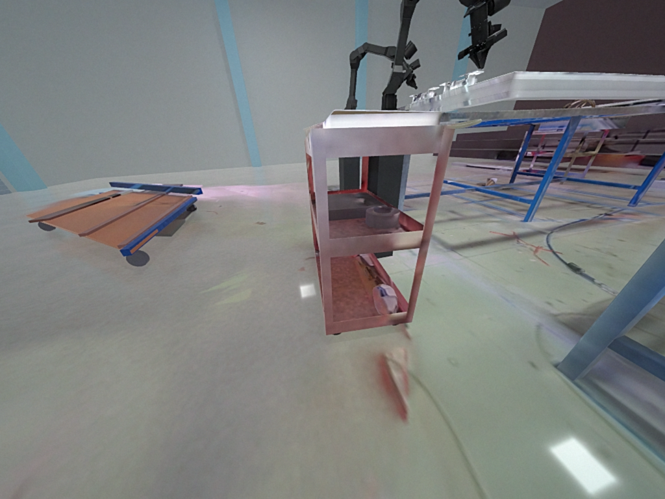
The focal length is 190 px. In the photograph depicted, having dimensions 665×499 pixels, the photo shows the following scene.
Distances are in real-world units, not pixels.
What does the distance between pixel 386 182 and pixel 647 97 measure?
1.33 meters

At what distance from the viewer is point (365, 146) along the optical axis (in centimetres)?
45.0

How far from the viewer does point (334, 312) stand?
2.610 feet

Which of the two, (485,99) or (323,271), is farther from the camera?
(485,99)

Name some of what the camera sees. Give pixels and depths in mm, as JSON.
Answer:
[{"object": "blue hose", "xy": [576, 269], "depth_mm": 1047}, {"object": "red rack", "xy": [338, 255], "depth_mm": 574}]

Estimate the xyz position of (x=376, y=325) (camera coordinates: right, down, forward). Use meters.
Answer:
(0.170, 0.288, 0.741)

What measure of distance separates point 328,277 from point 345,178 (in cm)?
121.4

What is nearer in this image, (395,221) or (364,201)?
(395,221)

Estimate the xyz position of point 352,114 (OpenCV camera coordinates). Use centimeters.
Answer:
(4.5, -29.6, 42.6)

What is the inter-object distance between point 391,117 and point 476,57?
0.85 m

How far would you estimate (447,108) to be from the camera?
3.357 ft

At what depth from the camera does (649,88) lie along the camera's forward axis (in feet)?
3.04

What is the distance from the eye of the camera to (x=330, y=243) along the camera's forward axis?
55.1 cm

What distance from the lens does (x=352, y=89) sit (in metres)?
1.37

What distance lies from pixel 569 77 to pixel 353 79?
109.3cm

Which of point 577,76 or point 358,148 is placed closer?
point 358,148

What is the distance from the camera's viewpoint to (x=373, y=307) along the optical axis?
2.680ft

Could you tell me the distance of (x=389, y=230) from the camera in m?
0.69
